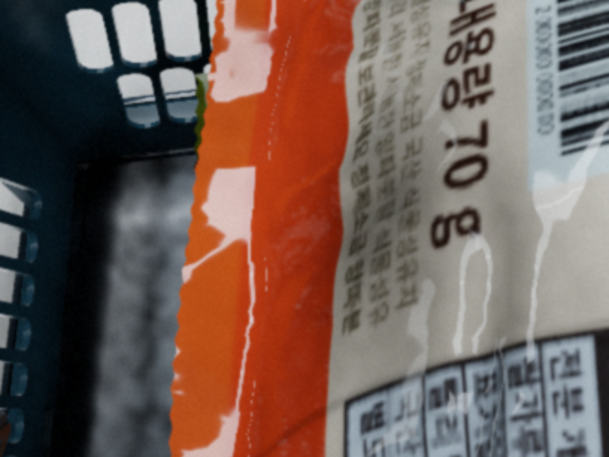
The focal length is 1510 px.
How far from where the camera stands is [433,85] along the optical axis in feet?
0.677

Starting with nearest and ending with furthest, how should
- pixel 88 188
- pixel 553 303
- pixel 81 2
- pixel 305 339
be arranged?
pixel 553 303 → pixel 305 339 → pixel 81 2 → pixel 88 188

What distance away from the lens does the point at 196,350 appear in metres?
0.220

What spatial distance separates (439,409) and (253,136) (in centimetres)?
6.9

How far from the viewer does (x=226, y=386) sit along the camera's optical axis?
0.709 feet

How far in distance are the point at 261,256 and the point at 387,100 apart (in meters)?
0.031

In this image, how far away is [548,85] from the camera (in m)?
0.195

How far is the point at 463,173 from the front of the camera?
19.5 centimetres

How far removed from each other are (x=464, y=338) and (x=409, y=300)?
0.010 meters

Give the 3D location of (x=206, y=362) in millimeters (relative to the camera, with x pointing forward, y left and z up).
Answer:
(219, 14, -19)

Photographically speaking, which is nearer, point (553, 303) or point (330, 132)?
point (553, 303)

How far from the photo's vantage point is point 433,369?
18.6cm

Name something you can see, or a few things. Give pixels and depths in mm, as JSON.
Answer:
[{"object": "dark blue crate", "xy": [100, 380], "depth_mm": 311}]

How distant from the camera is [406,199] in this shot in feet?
0.656

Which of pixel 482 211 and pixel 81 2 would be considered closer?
pixel 482 211

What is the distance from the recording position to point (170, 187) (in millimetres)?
325

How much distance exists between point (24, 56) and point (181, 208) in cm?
5.0

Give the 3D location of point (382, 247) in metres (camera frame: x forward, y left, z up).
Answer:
(0.199, -0.010, -0.002)
